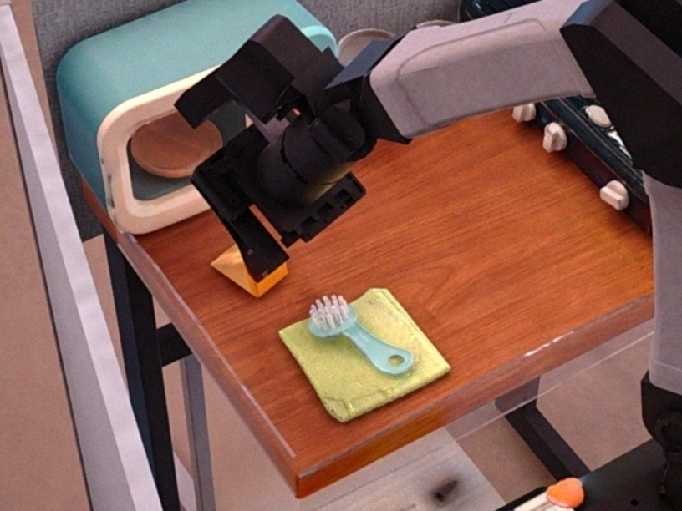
What's the length of the vector from the turquoise scrub brush at <346, 323> to the spot at <276, 220>?
12 centimeters

Let me check the distance from the spot at <363, 130> to the spot at <395, 339>.
28 centimeters

How much distance separates the camera from the spot at <341, 195>?
127 centimeters

